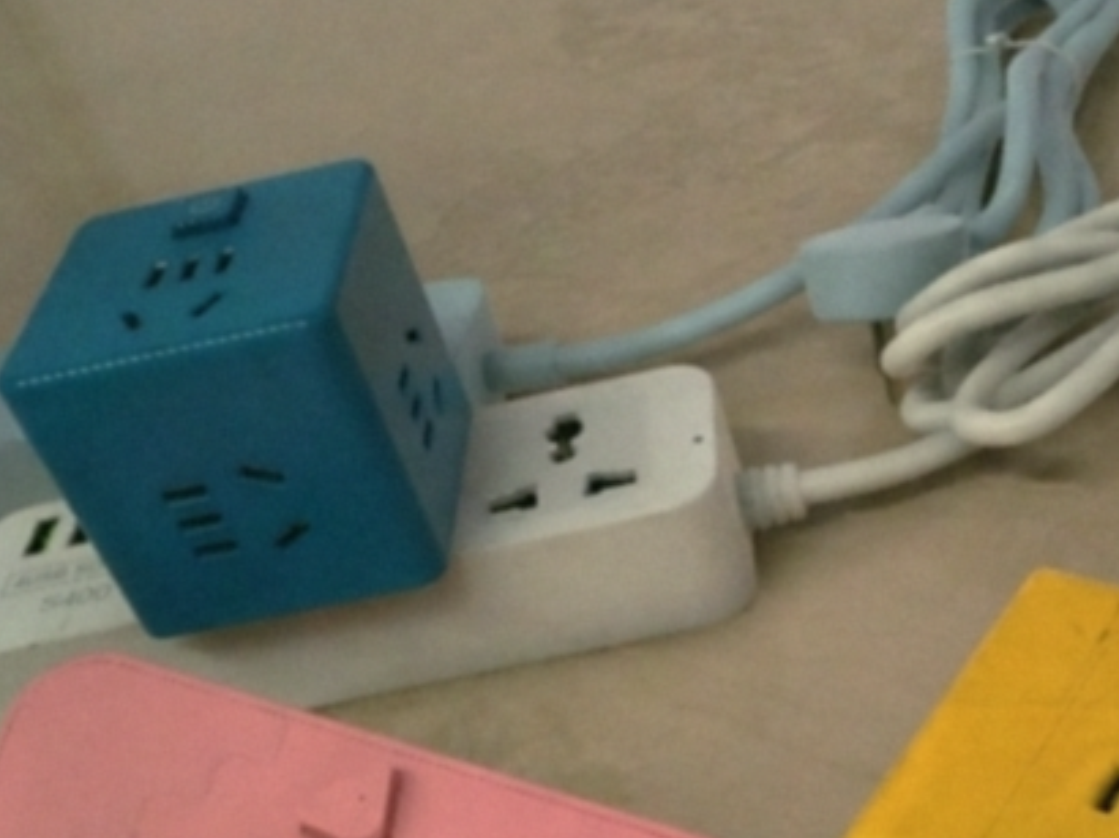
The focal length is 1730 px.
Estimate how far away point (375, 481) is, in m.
0.302
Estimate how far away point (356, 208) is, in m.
0.309
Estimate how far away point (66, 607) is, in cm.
33.9
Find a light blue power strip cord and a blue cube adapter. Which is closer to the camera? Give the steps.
Light blue power strip cord: at (642, 345), depth ≈ 39.9 cm
Blue cube adapter: at (214, 462), depth ≈ 29.7 cm
Depths: 29.7 < 39.9
Closer to the camera: blue cube adapter
